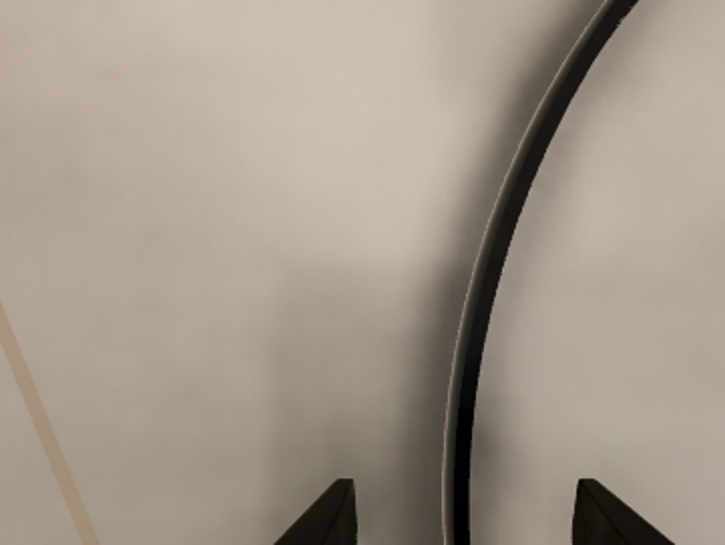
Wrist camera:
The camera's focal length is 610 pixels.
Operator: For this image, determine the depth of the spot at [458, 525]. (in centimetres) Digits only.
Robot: 11.1
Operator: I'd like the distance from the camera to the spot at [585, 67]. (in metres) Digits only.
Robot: 0.114
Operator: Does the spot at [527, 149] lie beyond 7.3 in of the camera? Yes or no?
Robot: No.
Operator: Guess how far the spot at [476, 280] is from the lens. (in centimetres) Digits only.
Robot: 11.5
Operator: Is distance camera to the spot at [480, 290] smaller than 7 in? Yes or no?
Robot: Yes.
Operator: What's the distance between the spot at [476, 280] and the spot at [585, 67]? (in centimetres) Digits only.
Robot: 4.5
